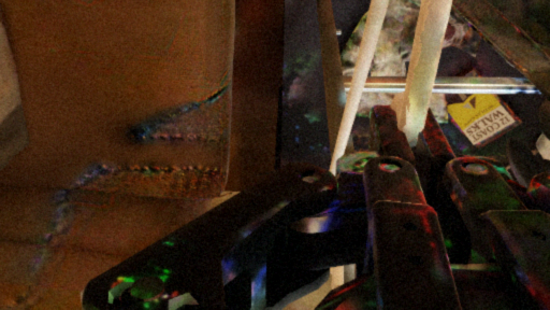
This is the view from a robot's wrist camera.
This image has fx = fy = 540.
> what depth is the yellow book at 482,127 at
The yellow book at 482,127 sits about 117.9 cm away.
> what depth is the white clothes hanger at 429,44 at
The white clothes hanger at 429,44 sits about 12.8 cm away.
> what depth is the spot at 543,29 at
The spot at 543,29 sits about 70.4 cm away.
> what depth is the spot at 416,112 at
The spot at 416,112 sits about 14.0 cm away.
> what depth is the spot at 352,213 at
The spot at 352,213 sits about 11.9 cm away.
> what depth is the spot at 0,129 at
The spot at 0,129 sits about 117.1 cm away.
